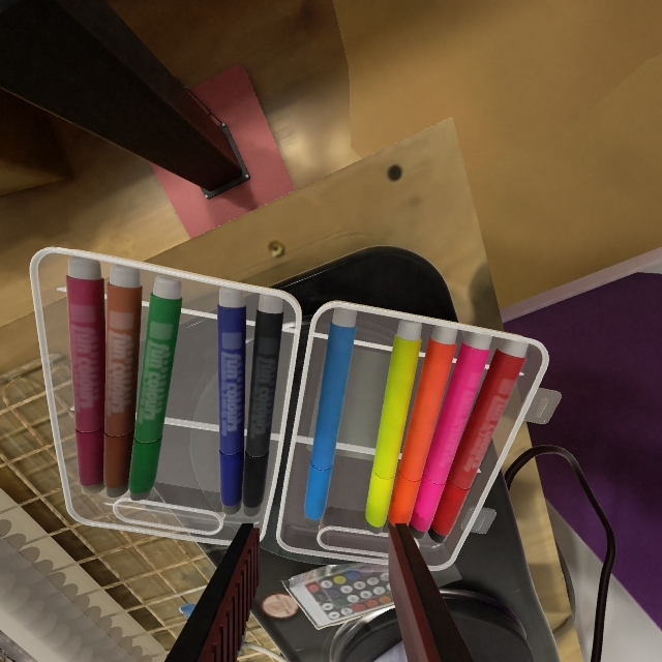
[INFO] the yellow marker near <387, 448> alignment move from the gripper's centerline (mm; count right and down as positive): (30, -34)
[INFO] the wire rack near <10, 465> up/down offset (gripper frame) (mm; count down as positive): 10
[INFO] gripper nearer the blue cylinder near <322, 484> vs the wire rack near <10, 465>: blue cylinder
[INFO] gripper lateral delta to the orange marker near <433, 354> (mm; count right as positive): 47
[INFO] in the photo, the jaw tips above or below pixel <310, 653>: above
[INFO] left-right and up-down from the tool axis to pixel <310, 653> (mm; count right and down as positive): (-14, 172)
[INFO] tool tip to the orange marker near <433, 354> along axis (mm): 5
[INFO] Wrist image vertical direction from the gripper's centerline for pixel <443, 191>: up
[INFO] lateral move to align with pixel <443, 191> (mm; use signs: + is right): 71
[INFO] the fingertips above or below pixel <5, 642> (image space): above
